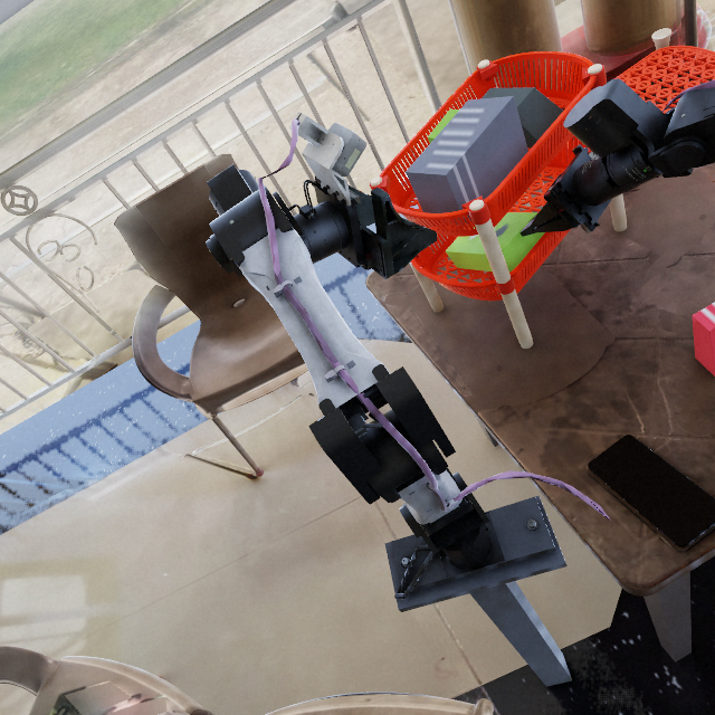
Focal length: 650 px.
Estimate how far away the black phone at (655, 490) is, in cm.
84.4
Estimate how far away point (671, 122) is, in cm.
71.2
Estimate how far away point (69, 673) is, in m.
1.42
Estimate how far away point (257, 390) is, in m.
1.69
